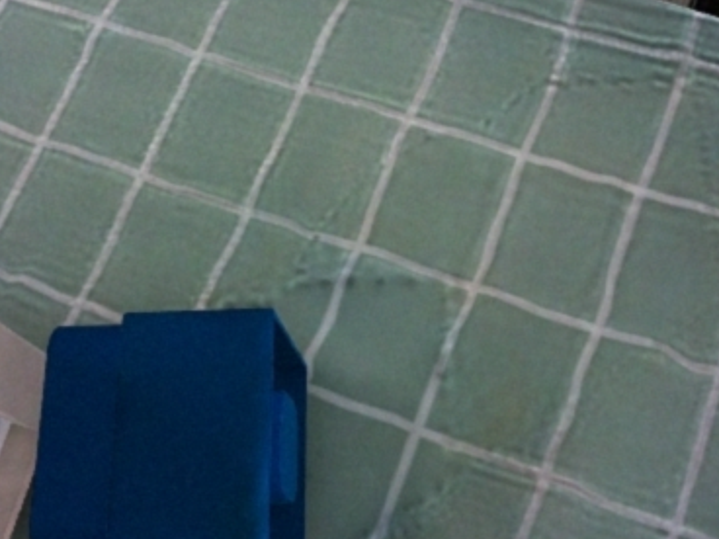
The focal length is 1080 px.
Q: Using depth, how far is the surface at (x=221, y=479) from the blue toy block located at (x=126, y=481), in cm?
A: The distance from the surface at (x=221, y=479) to the blue toy block located at (x=126, y=481) is 2.4 cm.
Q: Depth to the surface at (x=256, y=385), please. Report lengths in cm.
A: In this image, the depth of the surface at (x=256, y=385) is roughly 27.2 cm.
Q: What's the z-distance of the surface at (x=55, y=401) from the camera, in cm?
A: Measured from the camera, the surface at (x=55, y=401) is 27.7 cm away.
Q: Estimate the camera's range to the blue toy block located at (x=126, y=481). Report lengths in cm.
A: The camera's distance to the blue toy block located at (x=126, y=481) comes out to 26.8 cm.
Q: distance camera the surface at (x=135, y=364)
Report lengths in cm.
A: By my estimate, the surface at (x=135, y=364) is 27.7 cm from the camera.
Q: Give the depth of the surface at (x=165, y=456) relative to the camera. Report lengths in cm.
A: Seen from the camera, the surface at (x=165, y=456) lies at a depth of 26.9 cm.
